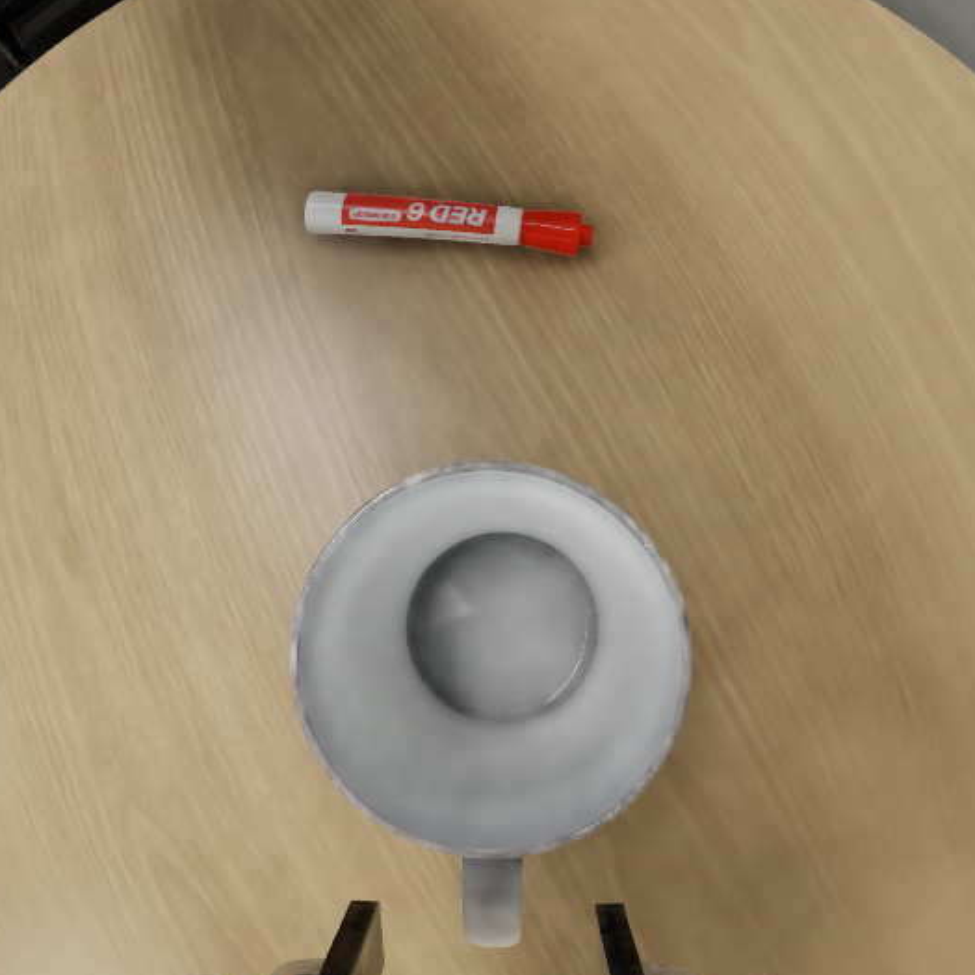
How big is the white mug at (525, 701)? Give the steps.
Physical span: about 9.0 cm
Edges: (360, 507), (620, 811)
Span in the image = sqrt((620 - 360)^2 + (811 - 507)^2) = 400 px
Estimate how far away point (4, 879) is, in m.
0.264
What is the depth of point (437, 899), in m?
0.263
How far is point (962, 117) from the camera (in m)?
0.292
